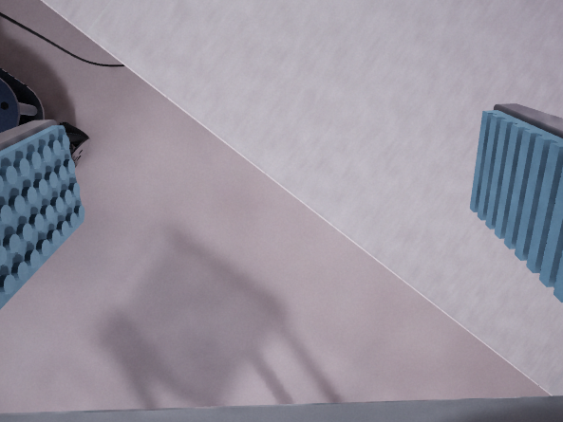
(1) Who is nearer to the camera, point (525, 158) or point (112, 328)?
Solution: Point (525, 158).
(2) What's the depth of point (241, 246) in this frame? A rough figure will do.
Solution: 116 centimetres.
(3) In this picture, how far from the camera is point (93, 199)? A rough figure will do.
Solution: 107 centimetres.
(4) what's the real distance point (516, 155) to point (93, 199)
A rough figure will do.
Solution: 110 centimetres.
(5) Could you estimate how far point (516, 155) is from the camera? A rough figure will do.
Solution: 8 centimetres.
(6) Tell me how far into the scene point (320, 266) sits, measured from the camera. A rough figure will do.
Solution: 121 centimetres.
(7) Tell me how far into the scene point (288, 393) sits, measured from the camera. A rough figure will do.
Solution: 124 centimetres.
